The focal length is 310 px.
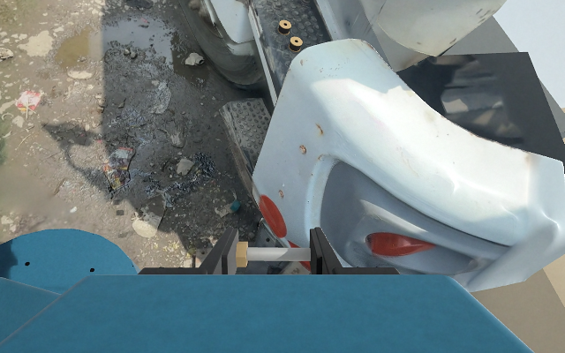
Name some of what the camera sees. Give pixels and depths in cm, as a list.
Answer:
- bolt [294,253]: 19.0 cm

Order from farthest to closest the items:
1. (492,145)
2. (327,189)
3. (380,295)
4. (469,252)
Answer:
1. (327,189)
2. (469,252)
3. (492,145)
4. (380,295)

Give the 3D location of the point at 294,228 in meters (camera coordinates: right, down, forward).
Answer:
(0.021, 0.093, 0.557)

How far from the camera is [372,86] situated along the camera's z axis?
335 millimetres

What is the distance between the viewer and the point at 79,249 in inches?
39.52

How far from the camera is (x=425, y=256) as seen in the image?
1.342 feet

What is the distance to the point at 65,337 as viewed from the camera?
0.080m

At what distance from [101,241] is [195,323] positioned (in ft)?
3.674

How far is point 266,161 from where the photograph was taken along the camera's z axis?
1.722 feet

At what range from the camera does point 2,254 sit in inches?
37.48

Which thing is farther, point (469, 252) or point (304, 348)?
point (469, 252)

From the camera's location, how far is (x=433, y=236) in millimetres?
363

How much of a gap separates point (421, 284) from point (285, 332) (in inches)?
2.07

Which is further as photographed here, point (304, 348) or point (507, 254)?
point (507, 254)

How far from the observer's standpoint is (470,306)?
93 millimetres

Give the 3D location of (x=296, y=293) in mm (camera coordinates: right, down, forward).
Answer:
(4, 38, 100)

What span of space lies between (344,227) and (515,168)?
8.29 inches

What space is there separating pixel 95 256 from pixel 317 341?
1133mm
